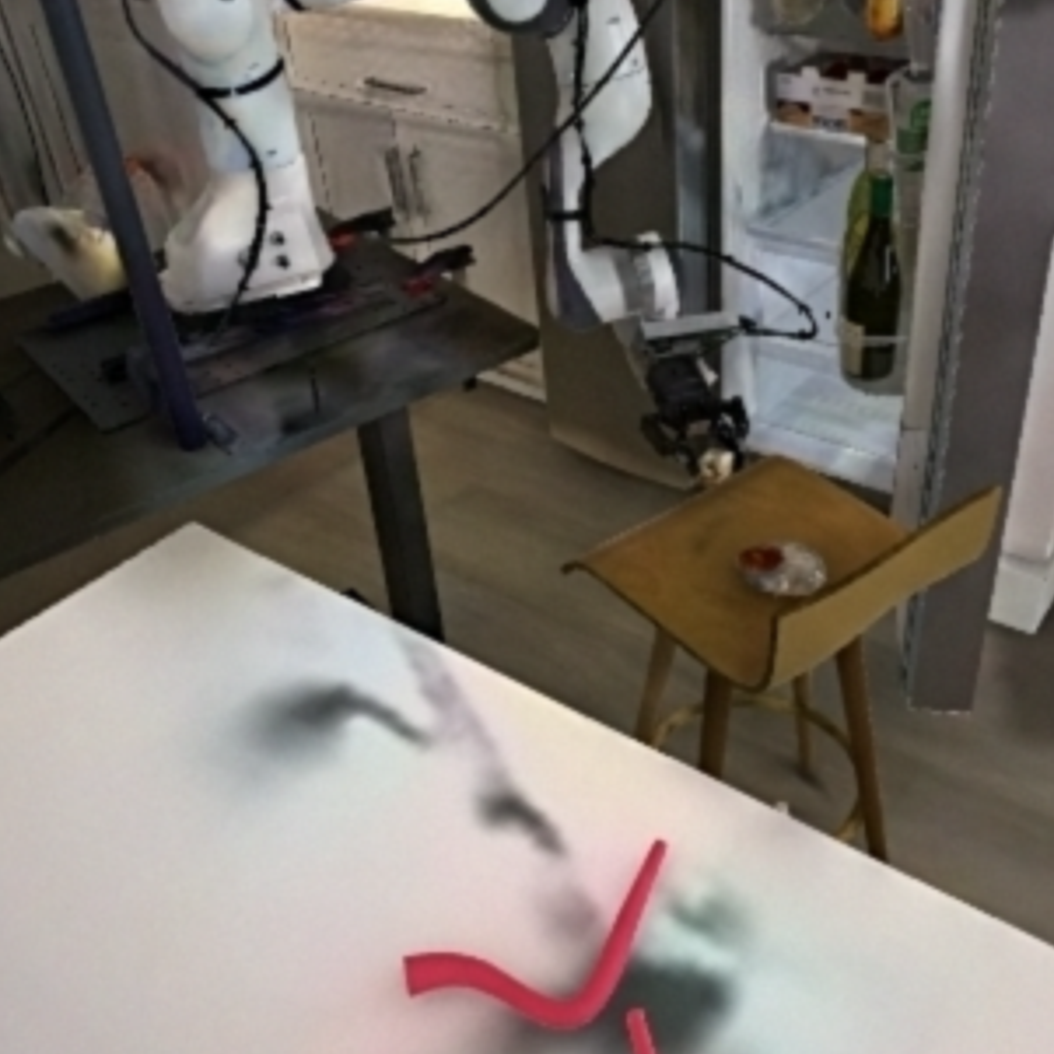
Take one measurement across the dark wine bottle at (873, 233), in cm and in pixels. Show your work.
True span ≈ 21.4 cm
Opposite edges: (873, 175), (873, 336)
Span in the image = 336 - 175 = 161 px
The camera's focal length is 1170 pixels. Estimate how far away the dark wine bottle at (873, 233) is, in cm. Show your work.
Depth = focal length · true span / span in the image = 1170 · 21.4 / 161 = 155.5 cm
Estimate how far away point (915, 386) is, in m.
1.59
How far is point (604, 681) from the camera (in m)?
2.10
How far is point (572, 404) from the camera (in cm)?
258.6
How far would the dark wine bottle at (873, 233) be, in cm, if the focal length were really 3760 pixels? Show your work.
Depth = focal length · true span / span in the image = 3760 · 21.4 / 161 = 499.8 cm
